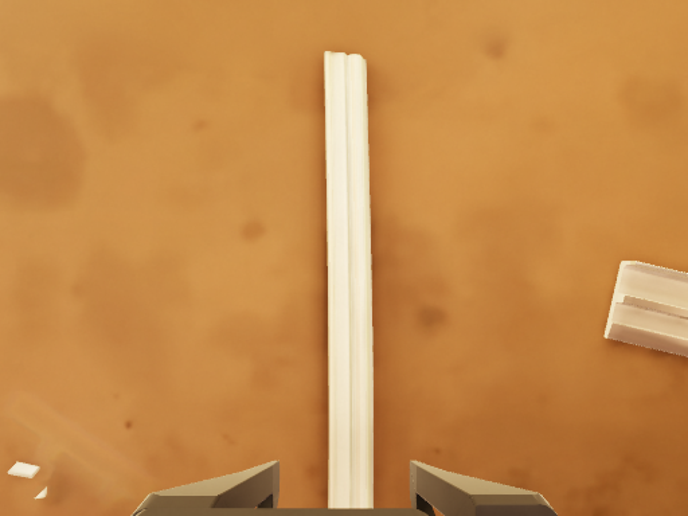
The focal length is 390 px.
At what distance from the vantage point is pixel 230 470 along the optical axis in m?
0.212

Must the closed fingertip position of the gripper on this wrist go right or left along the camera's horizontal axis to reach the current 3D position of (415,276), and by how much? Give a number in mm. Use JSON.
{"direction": "right", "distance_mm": 39}

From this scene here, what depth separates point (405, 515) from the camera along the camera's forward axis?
0.087 meters

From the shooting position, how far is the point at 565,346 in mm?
215

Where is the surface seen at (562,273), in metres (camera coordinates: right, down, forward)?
(0.121, 0.009, 0.215)

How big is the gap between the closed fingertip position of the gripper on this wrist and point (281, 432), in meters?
0.060

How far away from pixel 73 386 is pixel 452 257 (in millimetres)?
219

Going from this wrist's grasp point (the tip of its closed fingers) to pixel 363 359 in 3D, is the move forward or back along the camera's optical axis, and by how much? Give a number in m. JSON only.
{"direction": "forward", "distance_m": 0.038}

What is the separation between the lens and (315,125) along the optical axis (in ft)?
0.702

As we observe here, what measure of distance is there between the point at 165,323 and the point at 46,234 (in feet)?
0.267

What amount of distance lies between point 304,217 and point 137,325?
0.109m

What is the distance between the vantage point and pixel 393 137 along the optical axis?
215 millimetres

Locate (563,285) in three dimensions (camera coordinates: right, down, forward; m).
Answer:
(0.122, 0.015, 0.215)

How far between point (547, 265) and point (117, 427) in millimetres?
252

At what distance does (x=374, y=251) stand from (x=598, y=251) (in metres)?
0.125

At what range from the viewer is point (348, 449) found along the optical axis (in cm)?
19.9

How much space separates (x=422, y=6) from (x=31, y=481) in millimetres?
337

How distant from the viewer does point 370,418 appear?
204 millimetres

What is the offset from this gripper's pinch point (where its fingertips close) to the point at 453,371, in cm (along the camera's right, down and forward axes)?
(6.0, -3.0, 5.0)

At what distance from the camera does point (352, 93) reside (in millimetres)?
208

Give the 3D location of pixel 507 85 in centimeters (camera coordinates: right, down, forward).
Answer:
(9.1, -9.6, 21.6)

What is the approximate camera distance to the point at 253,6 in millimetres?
214
